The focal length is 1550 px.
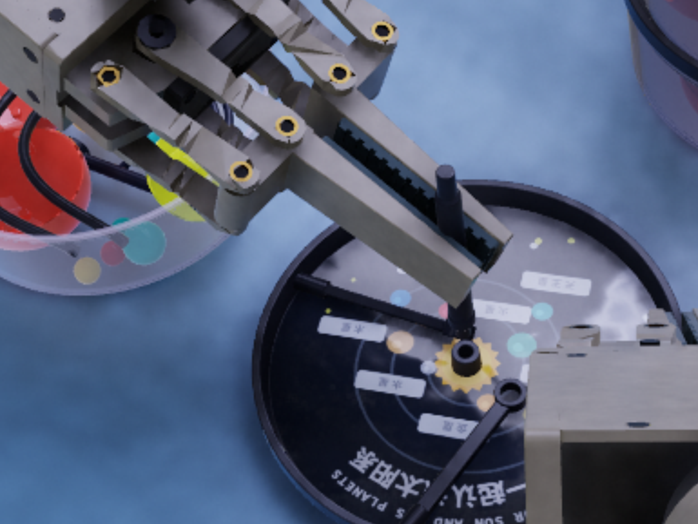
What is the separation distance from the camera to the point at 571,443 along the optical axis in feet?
0.862

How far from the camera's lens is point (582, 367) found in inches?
12.52

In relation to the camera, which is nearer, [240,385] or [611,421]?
[611,421]

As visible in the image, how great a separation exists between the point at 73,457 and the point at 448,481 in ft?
0.378

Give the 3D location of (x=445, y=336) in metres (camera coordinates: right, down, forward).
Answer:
(0.029, 0.023, 0.472)

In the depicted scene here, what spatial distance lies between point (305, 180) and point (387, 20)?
0.050 m

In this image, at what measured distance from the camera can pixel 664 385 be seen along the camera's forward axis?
0.297 meters

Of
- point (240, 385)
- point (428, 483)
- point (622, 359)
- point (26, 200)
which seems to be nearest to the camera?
point (622, 359)

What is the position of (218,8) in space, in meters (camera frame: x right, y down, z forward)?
(-0.036, -0.069, 0.422)

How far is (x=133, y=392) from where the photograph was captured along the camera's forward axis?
0.480m

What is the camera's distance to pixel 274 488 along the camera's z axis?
45.4cm

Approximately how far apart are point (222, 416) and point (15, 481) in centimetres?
6.5

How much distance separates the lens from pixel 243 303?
19.45 inches

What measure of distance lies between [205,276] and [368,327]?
6.0 cm

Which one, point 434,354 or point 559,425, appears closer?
point 559,425

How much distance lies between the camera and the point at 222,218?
0.417 meters

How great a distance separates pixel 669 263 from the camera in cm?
48.3
